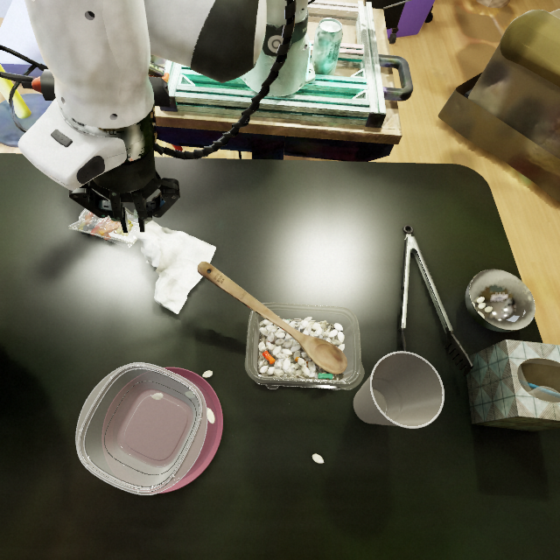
How far back from the lens is the brown wooden spoon at x=319, y=352, in cm? Roughly is fine. Answer: around 64 cm
how far is the round bowl at x=488, y=283 from the surface at x=314, y=177 in real life
Answer in cm. Roughly is fine. Answer: around 43 cm
what is distance of the white crumpled paper towel at x=164, y=248 to the camera
Answer in cm. Roughly is fine. Answer: around 71 cm
Depth estimate for the round bowl at x=488, y=283, please. Answer in cm. Roughly is fine. Answer: around 74 cm
Compare the surface at x=338, y=262 with the surface at x=223, y=472: which one is closer to the camera? Answer: the surface at x=223, y=472
Which is closer to the camera if you compare the surface at x=236, y=169 and the tall plastic cup at x=383, y=395? Answer: the tall plastic cup at x=383, y=395
Depth-wise, which is further back, the surface at x=314, y=177 or the surface at x=29, y=366? Answer: the surface at x=314, y=177
So how far away from us is the clear empty plastic container at x=152, y=392 in this picture, in cm? Roughly is fine. Answer: around 62 cm
